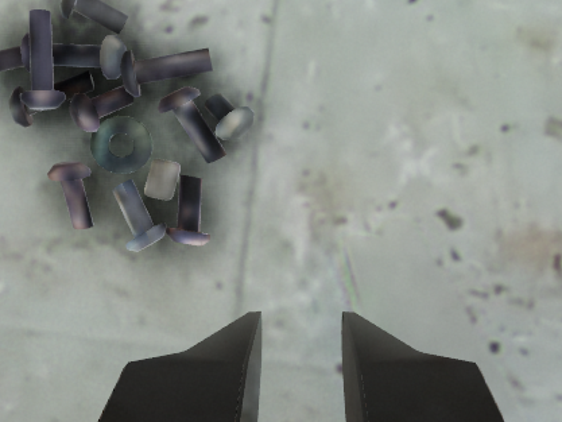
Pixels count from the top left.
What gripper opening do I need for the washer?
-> 0.5 inches
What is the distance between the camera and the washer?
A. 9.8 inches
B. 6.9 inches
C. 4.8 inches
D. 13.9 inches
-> B
